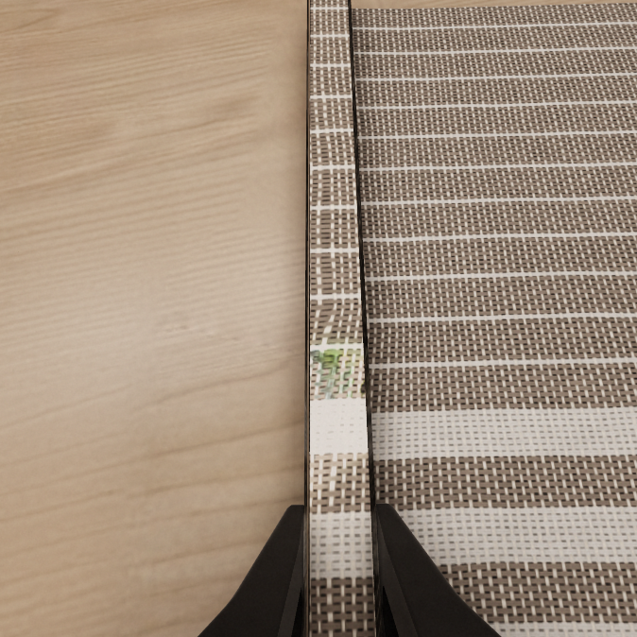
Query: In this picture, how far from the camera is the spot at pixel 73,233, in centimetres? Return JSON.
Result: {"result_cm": 15.3}
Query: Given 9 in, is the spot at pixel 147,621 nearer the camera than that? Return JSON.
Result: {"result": true}
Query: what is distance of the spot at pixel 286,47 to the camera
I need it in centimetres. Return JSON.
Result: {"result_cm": 18.3}
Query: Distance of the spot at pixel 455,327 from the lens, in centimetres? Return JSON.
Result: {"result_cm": 13.0}
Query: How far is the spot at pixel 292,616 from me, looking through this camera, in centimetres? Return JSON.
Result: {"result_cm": 7.5}
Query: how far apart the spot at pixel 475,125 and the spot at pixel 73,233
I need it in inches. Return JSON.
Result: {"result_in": 5.2}
